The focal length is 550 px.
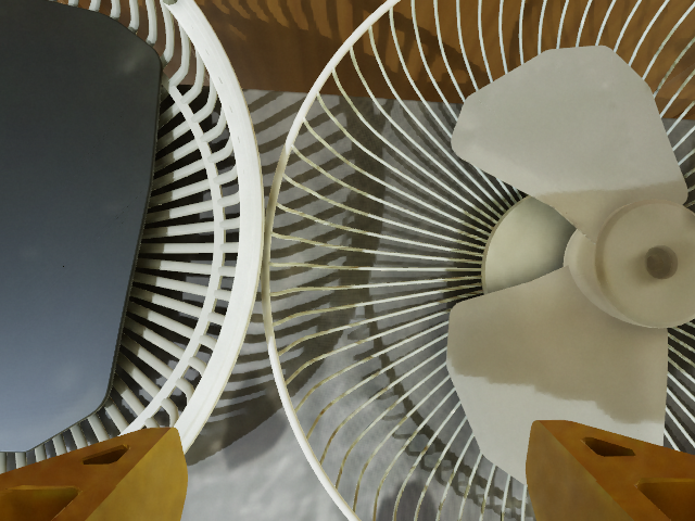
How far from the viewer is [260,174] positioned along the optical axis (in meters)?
0.17

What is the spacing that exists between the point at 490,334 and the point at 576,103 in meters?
0.09

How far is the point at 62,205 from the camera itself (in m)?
0.20

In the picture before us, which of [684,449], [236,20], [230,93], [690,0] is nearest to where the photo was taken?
[230,93]

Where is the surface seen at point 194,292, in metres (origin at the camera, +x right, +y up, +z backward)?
(-0.058, -0.012, -0.209)

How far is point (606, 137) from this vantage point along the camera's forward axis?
0.696ft

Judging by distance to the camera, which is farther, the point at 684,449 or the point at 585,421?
the point at 684,449

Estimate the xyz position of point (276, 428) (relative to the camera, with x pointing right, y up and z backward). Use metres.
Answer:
(-0.029, -0.068, -0.222)

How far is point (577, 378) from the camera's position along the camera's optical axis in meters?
0.20

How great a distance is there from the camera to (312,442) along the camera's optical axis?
22.2 centimetres

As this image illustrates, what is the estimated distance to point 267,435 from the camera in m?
0.22

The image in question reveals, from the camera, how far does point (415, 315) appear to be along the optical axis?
0.23 meters

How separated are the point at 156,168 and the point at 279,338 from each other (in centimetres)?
8.4

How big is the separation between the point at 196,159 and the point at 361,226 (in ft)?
0.25

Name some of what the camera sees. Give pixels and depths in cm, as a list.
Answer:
- cream wire fan guard (538, 239): 22.5 cm
- fan blade (634, 289): 19.4 cm

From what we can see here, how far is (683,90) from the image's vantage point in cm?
39.6

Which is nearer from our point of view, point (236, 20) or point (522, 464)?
point (522, 464)

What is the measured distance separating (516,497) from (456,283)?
0.291 feet
